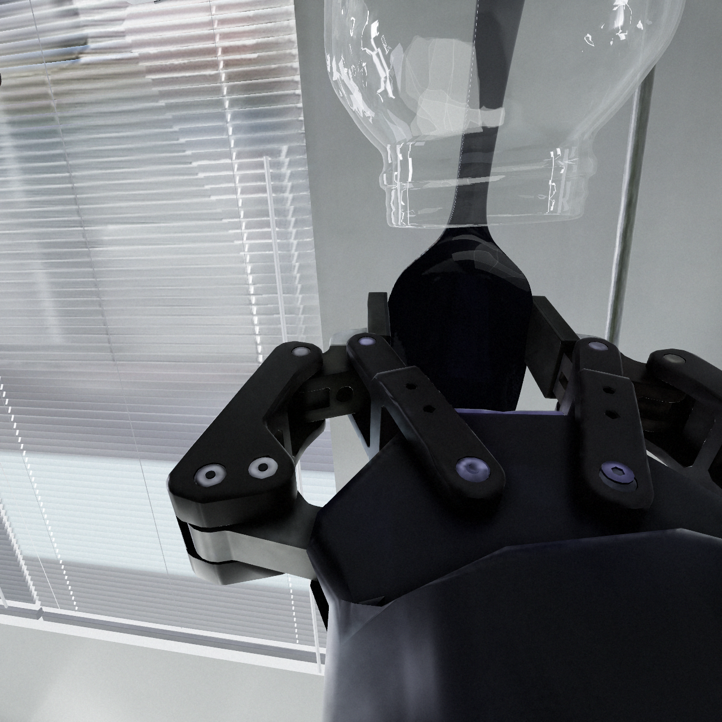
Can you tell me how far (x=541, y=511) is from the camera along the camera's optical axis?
79mm

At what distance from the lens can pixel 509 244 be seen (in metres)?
0.761

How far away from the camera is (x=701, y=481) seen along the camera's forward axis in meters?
0.112

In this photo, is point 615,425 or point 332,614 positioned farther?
point 615,425

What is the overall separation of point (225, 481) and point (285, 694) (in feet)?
5.095

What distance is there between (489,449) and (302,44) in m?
0.830

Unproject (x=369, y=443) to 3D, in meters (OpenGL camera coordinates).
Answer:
(0.002, -0.023, -0.124)

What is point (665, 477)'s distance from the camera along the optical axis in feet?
0.286

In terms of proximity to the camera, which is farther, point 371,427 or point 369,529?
point 371,427

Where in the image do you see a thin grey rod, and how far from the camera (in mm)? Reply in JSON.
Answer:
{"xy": [615, 333], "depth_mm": 496}

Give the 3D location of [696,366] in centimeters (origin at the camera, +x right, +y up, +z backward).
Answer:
(8.8, -0.2, -11.7)

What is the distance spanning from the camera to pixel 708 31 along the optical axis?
617mm

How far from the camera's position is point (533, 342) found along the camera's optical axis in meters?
0.156

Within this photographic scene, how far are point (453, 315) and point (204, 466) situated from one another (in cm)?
11.4

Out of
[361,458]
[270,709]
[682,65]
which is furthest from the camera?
[270,709]

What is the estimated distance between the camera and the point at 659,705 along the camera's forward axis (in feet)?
0.111

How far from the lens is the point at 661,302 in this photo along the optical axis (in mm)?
746
